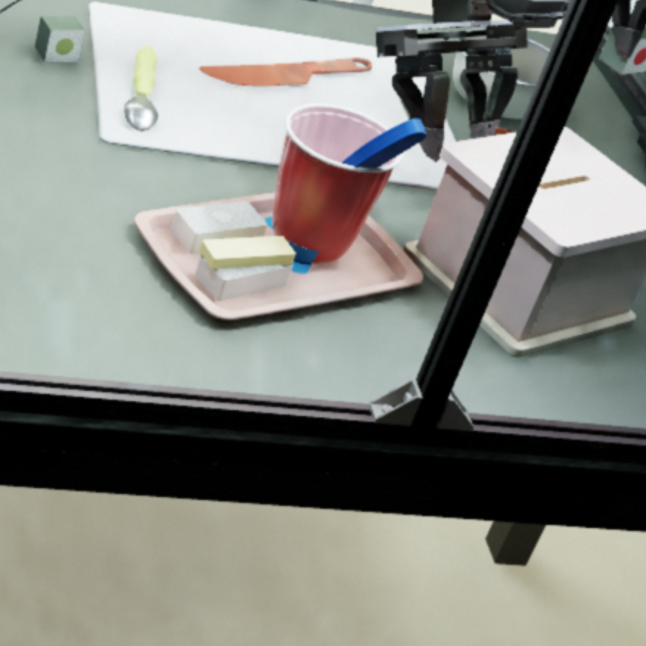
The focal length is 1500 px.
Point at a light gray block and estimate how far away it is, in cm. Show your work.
Position in the image: (221, 285)
Endpoints: (194, 275), (286, 285)
Span in the image = sqrt((286 - 194)^2 + (285 - 275)^2) = 93 px
Physical span ≈ 7.7 cm
Depth = focal length * physical span / span in the image = 1500 * 7.7 / 93 = 124.2 cm
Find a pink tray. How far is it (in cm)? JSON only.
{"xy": [378, 254], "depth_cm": 129.4}
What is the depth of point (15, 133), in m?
1.334
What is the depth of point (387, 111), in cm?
151.1
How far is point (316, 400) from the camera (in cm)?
108.5
